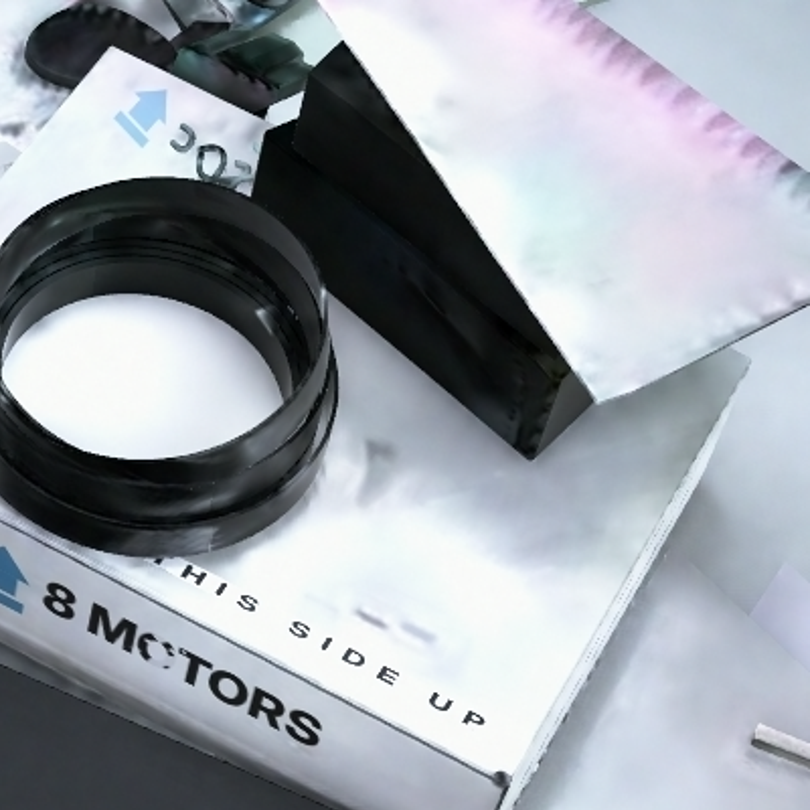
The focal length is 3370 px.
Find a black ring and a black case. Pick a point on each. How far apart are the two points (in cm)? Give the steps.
Black ring: at (211, 241), depth: about 185.1 cm
Black case: at (430, 322), depth: about 183.5 cm
Difference in the image plane: about 12.7 cm
Depth difference = 185.1 - 183.5 = 1.6 cm
Straight-line distance = sqrt(difference in the image plane^2 + depth difference^2) = sqrt(12.7^2 + 1.6^2) = 12.8 cm
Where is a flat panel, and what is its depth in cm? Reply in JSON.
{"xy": [653, 276], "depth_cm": 174.0}
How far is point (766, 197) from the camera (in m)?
1.777
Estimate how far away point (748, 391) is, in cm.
203.9
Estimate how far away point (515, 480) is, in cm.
182.9
